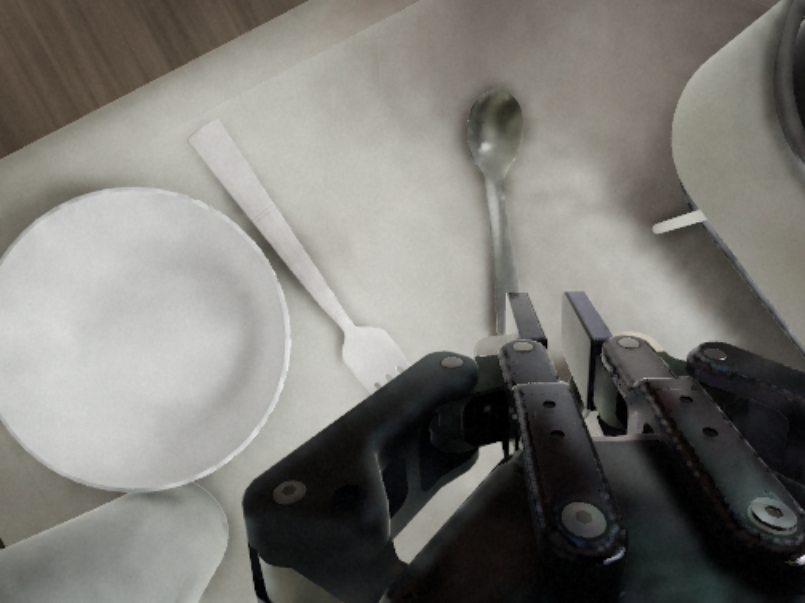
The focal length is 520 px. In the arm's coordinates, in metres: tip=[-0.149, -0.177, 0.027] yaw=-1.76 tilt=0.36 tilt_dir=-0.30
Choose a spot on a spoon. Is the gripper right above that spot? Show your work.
Spoon: pixel (500, 119)
Spot straight below the gripper: (505, 304)
Offset right in the picture ≈ 0.001 m
Offset up in the picture ≈ 0.095 m
Picture right, in the arm's axes = (cos(yaw), sin(yaw)) = (cos(-1.76), sin(-1.76)) = (-0.188, -0.982)
Picture up, in the arm's axes = (-sin(yaw), cos(yaw)) = (0.982, -0.188)
Move = offset right × picture right + offset up × picture up = 0.001 × (-0.188, -0.982) + 0.095 × (0.982, -0.188) = (0.093, -0.019) m
New position = tip + move = (-0.149, -0.177) + (0.093, -0.019) = (-0.056, -0.196) m
Length of the move = √(0.093² + (-0.019)²) = 0.095 m
Lined up (within 0.02 m)? 0.095 ≥ 0.02, so no
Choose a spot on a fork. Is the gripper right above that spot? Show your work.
Fork: pixel (229, 165)
Spot straight below the gripper: (505, 304)
Offset right in the picture ≈ -0.136 m
Offset up in the picture ≈ 0.075 m
Picture right, in the arm's axes = (cos(yaw), sin(yaw)) = (cos(-1.76), sin(-1.76)) = (-0.188, -0.982)
Picture up, in the arm's axes = (-sin(yaw), cos(yaw)) = (0.982, -0.188)
Move = offset right × picture right + offset up × picture up = -0.136 × (-0.188, -0.982) + 0.075 × (0.982, -0.188) = (0.099, 0.119) m
New position = tip + move = (-0.149, -0.177) + (0.099, 0.119) = (-0.050, -0.058) m
Length of the move = √(0.099² + 0.119²) = 0.155 m
Lined up (within 0.02 m)? 0.155 ≥ 0.02, so no
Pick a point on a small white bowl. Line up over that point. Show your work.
Small white bowl: pixel (98, 296)
Spot straight below the gripper: (505, 304)
Offset right in the picture ≈ -0.202 m
Offset up in the picture ≈ 0.011 m
Picture right, in the arm's axes = (cos(yaw), sin(yaw)) = (cos(-1.76), sin(-1.76)) = (-0.188, -0.982)
Picture up, in the arm's axes = (-sin(yaw), cos(yaw)) = (0.982, -0.188)
Move = offset right × picture right + offset up × picture up = -0.202 × (-0.188, -0.982) + 0.011 × (0.982, -0.188) = (0.049, 0.196) m
New position = tip + move = (-0.149, -0.177) + (0.049, 0.196) = (-0.100, 0.019) m
Length of the move = √(0.049² + 0.196²) = 0.202 m
Already lined up (within 0.02 m)? 0.202 ≥ 0.02, so no
